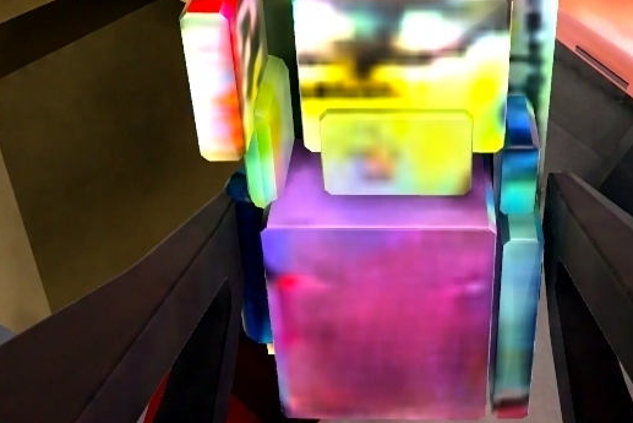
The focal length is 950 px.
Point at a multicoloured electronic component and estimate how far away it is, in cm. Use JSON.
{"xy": [416, 81], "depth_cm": 13.0}
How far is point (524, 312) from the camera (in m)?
0.15
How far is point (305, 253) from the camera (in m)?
0.14
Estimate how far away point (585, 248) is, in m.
0.12
